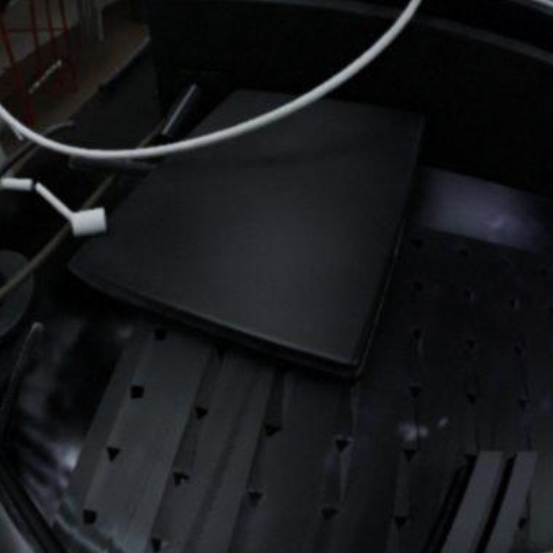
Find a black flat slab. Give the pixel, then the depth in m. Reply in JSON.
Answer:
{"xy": [283, 246], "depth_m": 0.152}

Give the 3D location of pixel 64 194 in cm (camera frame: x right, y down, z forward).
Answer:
(-12.6, -4.6, 21.0)

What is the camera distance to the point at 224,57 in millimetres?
211

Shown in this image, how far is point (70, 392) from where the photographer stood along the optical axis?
14.5 cm

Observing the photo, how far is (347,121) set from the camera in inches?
8.11

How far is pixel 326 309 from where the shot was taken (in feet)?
0.445

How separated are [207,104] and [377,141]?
0.368 feet

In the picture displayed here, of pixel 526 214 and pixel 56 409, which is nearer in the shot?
pixel 56 409

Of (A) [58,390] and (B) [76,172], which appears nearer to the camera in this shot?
(A) [58,390]

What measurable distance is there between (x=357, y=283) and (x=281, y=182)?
0.061m

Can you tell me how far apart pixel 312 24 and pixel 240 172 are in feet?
0.316

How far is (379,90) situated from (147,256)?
162 millimetres

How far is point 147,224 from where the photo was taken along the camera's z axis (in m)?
0.158

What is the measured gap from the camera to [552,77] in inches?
6.70

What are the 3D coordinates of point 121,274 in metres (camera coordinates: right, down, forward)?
(-0.059, 0.000, 0.143)

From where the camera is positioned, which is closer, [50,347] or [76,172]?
[50,347]

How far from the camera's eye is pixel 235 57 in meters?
0.210

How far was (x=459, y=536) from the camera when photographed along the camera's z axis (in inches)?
3.52
